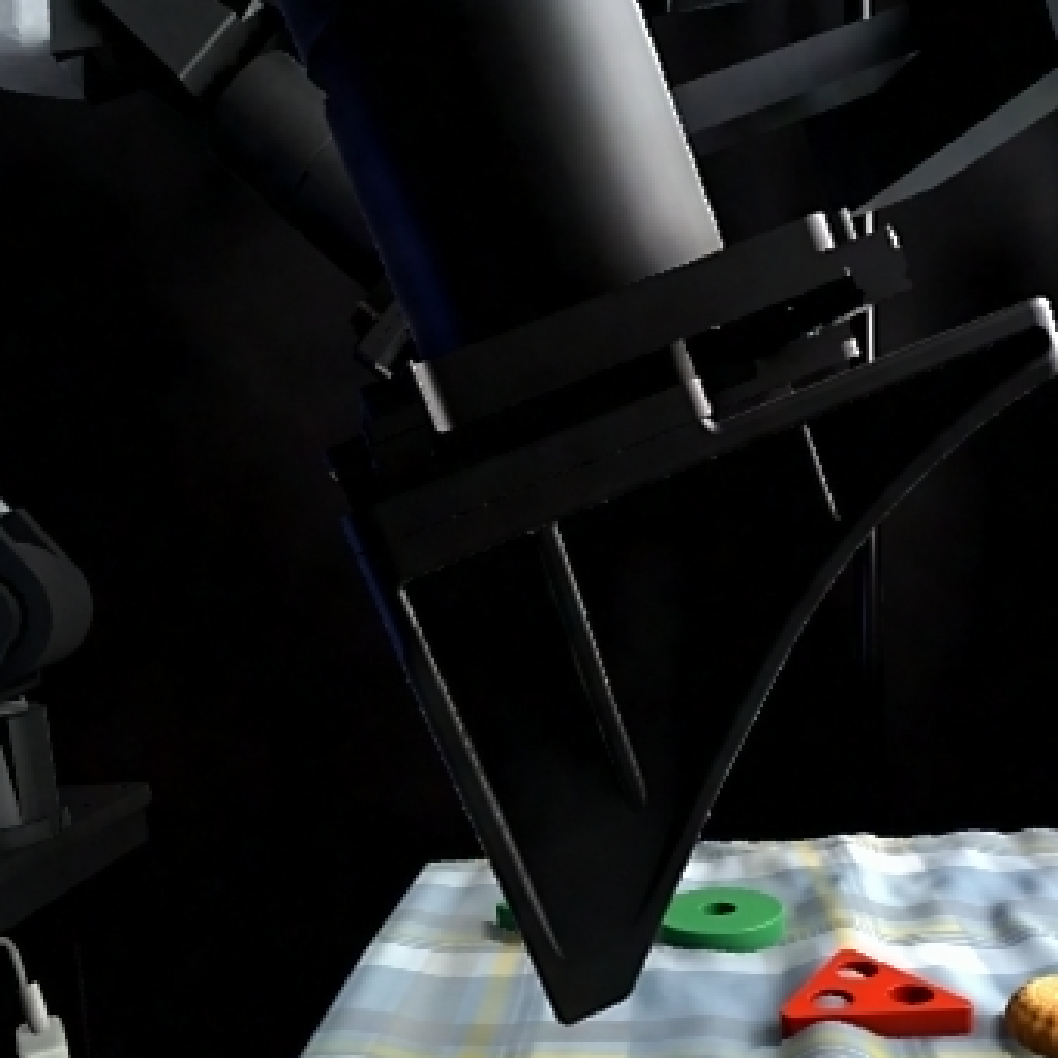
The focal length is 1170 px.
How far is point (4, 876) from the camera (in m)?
0.499
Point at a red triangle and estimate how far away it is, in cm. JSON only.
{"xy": [941, 1013], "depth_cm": 31.4}
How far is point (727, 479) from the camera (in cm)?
17.0
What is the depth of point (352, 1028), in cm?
34.4
